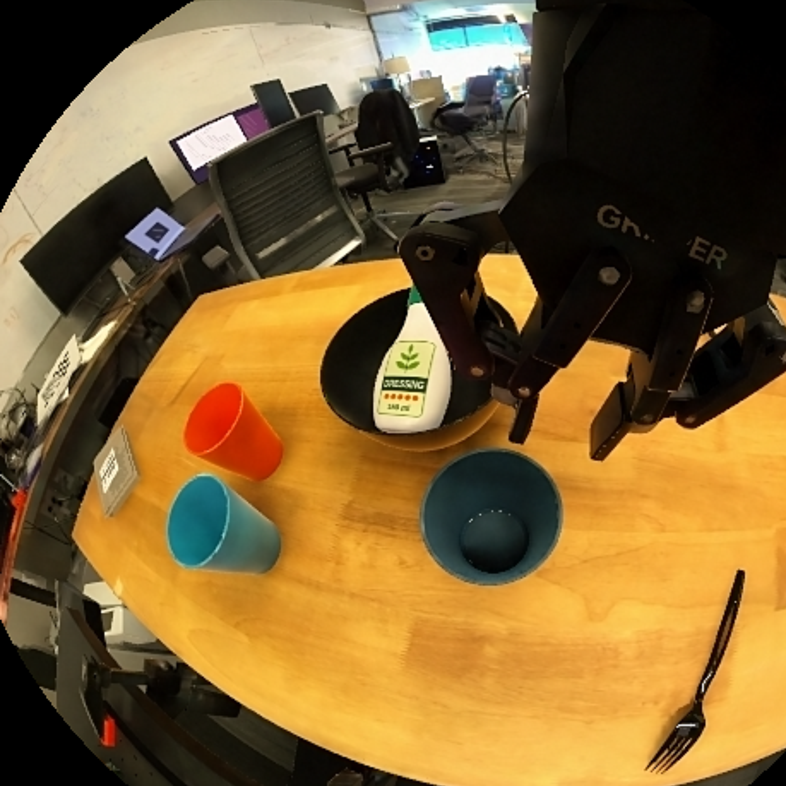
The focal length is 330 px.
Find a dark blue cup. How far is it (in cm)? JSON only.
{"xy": [473, 535], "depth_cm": 24.1}
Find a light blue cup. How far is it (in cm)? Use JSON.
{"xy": [208, 526], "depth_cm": 23.8}
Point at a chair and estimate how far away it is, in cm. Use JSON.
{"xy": [302, 204], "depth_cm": 98.0}
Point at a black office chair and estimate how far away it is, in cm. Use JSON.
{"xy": [386, 146], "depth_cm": 140.5}
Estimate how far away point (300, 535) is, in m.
0.267
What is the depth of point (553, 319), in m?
0.086
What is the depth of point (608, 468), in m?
0.251
